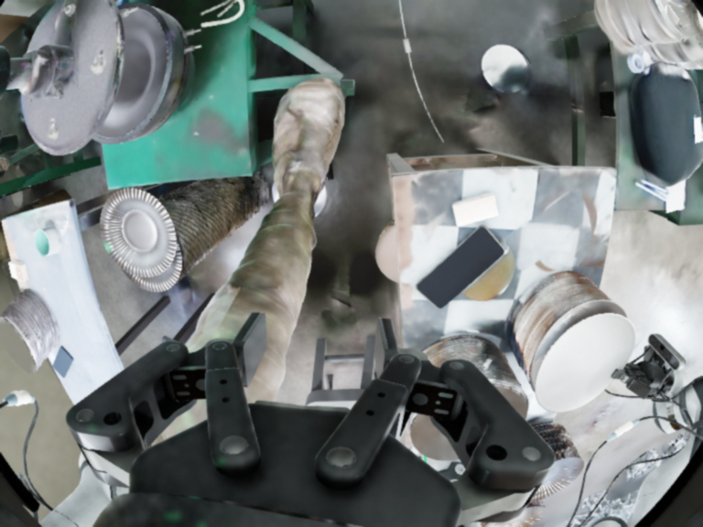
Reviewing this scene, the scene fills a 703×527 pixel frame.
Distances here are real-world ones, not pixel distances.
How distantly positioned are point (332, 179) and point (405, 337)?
32.81 inches

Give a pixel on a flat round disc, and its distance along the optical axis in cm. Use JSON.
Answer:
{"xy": [602, 335], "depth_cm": 43.2}

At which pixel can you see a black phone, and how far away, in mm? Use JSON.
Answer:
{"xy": [460, 260], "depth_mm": 541}

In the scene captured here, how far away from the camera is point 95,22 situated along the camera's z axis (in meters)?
0.215

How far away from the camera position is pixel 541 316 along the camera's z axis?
0.506 meters

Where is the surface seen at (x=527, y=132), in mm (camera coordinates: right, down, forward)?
(743, -554, 1128)

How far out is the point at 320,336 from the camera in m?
1.598

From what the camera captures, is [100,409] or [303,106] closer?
[100,409]

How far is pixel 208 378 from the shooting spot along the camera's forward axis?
0.087 m

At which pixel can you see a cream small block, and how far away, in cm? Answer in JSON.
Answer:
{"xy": [479, 211], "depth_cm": 50.1}

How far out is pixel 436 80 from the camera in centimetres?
108.2

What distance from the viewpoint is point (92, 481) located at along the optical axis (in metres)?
0.314

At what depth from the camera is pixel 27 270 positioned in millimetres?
648

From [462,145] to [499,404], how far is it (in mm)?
1279

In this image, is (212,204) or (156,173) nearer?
(156,173)

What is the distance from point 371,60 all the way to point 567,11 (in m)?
0.957

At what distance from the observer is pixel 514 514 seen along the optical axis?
6.4 centimetres

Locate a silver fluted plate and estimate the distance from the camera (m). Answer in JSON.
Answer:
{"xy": [141, 238], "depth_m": 0.634}

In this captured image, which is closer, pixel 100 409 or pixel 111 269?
pixel 100 409

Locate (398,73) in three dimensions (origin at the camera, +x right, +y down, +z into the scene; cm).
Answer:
(18.3, -73.9, 108.4)

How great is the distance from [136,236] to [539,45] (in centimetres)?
158.9
